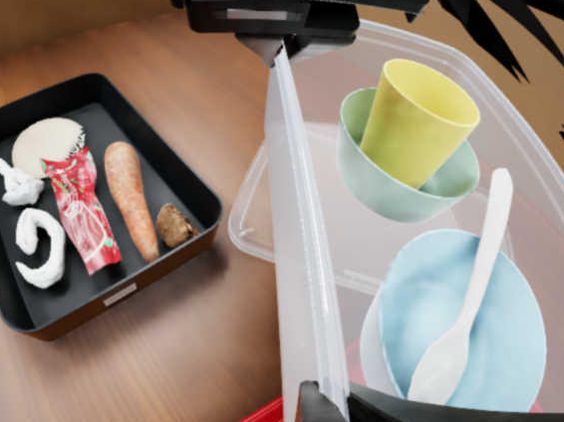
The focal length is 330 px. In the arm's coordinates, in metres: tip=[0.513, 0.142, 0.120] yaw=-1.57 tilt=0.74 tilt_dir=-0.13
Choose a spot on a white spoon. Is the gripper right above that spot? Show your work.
White spoon: pixel (453, 350)
Where the gripper would land: (249, 412)
Error right in the image ≈ 0.102 m
Error up in the image ≈ 0.015 m
Image right, in the arm's axes = (cos(yaw), sin(yaw)) = (cos(-1.57), sin(-1.57)) = (0.001, -1.000)
Image up, in the arm's axes = (-sin(yaw), cos(yaw)) = (1.000, 0.001)
Move = error right * image right + error up * image up = 0.102 * (0.001, -1.000) + 0.015 * (1.000, 0.001) = (0.015, -0.102) m
Target = tip + move = (0.513, 0.142) + (0.015, -0.102) = (0.528, 0.040) m
Distance to move = sqrt(0.015^2 + (-0.102)^2) = 0.103 m
Lined up (within 0.02 m)? 0.103 >= 0.02, so no
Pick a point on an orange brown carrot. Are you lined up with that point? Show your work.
Orange brown carrot: pixel (144, 232)
Where the gripper would land: (249, 412)
Error right in the image ≈ -0.083 m
Error up in the image ≈ 0.129 m
Image right, in the arm's axes = (cos(yaw), sin(yaw)) = (cos(-1.57), sin(-1.57)) = (0.001, -1.000)
Image up, in the arm's axes = (-sin(yaw), cos(yaw)) = (1.000, 0.001)
Move = error right * image right + error up * image up = -0.083 * (0.001, -1.000) + 0.129 * (1.000, 0.001) = (0.129, 0.083) m
Target = tip + move = (0.513, 0.142) + (0.129, 0.083) = (0.642, 0.225) m
Distance to move = sqrt(0.129^2 + 0.083^2) = 0.153 m
Lined up (within 0.02 m)? 0.153 >= 0.02, so no
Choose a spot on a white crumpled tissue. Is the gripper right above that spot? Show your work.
White crumpled tissue: pixel (22, 190)
Where the gripper would land: (249, 412)
Error right in the image ≈ -0.211 m
Error up in the image ≈ 0.159 m
Image right, in the arm's axes = (cos(yaw), sin(yaw)) = (cos(-1.57), sin(-1.57)) = (0.001, -1.000)
Image up, in the arm's axes = (-sin(yaw), cos(yaw)) = (1.000, 0.001)
Move = error right * image right + error up * image up = -0.211 * (0.001, -1.000) + 0.159 * (1.000, 0.001) = (0.159, 0.211) m
Target = tip + move = (0.513, 0.142) + (0.159, 0.211) = (0.672, 0.353) m
Distance to move = sqrt(0.159^2 + 0.211^2) = 0.264 m
Lined up (within 0.02 m)? 0.264 >= 0.02, so no
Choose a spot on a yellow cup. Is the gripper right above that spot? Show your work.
Yellow cup: pixel (421, 133)
Where the gripper would land: (249, 412)
Error right in the image ≈ 0.087 m
Error up in the image ≈ 0.132 m
Image right, in the arm's axes = (cos(yaw), sin(yaw)) = (cos(-1.57), sin(-1.57)) = (0.001, -1.000)
Image up, in the arm's axes = (-sin(yaw), cos(yaw)) = (1.000, 0.001)
Move = error right * image right + error up * image up = 0.087 * (0.001, -1.000) + 0.132 * (1.000, 0.001) = (0.132, -0.087) m
Target = tip + move = (0.513, 0.142) + (0.132, -0.087) = (0.645, 0.055) m
Distance to move = sqrt(0.132^2 + (-0.087)^2) = 0.158 m
Lined up (within 0.02 m)? 0.158 >= 0.02, so no
